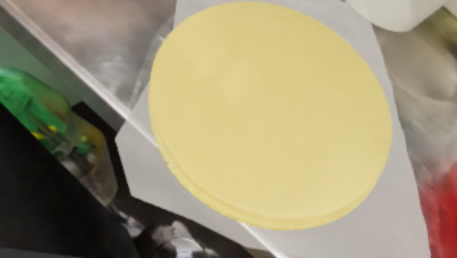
For a two-finger grasp, how wide is the yellow dough round at [231, 129]? (in cm)

14.8 cm.

